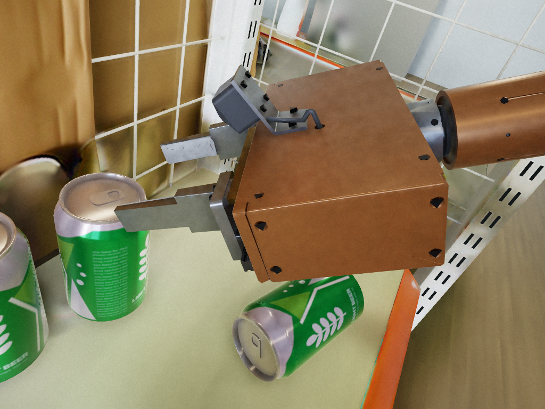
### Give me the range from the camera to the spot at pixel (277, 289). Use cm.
29.9 cm or so.

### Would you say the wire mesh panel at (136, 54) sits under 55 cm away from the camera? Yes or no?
yes

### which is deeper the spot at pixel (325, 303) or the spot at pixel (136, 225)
The spot at pixel (325, 303) is farther.

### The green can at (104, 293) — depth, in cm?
The green can at (104, 293) sits about 26.6 cm away.

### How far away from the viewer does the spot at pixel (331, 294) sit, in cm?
29.8 cm.

